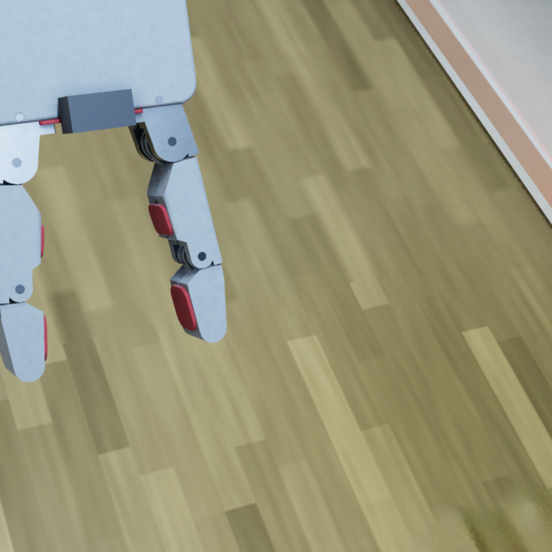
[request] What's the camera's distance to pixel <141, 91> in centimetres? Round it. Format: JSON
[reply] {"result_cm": 72}
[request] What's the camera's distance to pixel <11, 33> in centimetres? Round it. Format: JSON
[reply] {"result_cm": 68}
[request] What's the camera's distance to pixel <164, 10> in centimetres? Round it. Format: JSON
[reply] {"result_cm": 72}
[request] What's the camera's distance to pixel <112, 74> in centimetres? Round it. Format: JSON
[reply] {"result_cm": 71}
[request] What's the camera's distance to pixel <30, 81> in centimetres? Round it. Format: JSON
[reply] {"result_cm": 69}
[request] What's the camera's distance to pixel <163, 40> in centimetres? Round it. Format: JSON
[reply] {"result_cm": 72}
